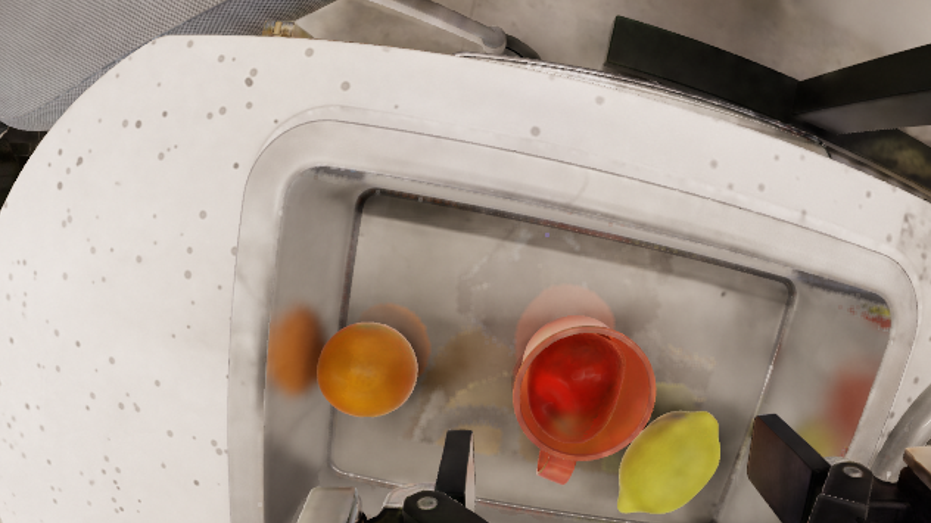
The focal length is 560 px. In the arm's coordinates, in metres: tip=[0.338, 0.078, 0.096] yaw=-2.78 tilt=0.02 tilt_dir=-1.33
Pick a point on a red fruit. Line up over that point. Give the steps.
Red fruit: pixel (561, 404)
Going straight down, the gripper lands at: (593, 387)
Error right in the picture ≈ -0.011 m
Error up in the picture ≈ -0.007 m
Picture right, in the arm's axes = (cos(yaw), sin(yaw)) = (cos(-2.78), sin(-2.78)) = (-0.935, -0.354)
Picture up, in the arm's axes = (-sin(yaw), cos(yaw)) = (0.354, -0.935)
Move = error right · picture right + error up · picture up = -0.011 · (-0.935, -0.354) + (-0.007) · (0.354, -0.935) = (0.008, 0.010) m
Goal = tip + move = (0.338, 0.078) + (0.008, 0.010) = (0.346, 0.088) m
Distance to move = √(0.008² + 0.010²) = 0.013 m
Lined up already (within 0.02 m)? 0.013 < 0.02, so yes
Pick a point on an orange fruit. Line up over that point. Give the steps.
Orange fruit: pixel (383, 379)
Going straight down, the gripper lands at: (593, 387)
Error right in the picture ≈ -0.081 m
Error up in the picture ≈ 0.001 m
Picture right, in the arm's axes = (cos(yaw), sin(yaw)) = (cos(-2.78), sin(-2.78)) = (-0.935, -0.354)
Picture up, in the arm's axes = (-sin(yaw), cos(yaw)) = (0.354, -0.935)
Move = error right · picture right + error up · picture up = -0.081 · (-0.935, -0.354) + 0.001 · (0.354, -0.935) = (0.076, 0.028) m
Goal = tip + move = (0.338, 0.078) + (0.076, 0.028) = (0.414, 0.106) m
Distance to move = √(0.076² + 0.028²) = 0.081 m
Lined up already (within 0.02 m)? 0.081 ≥ 0.02, so no
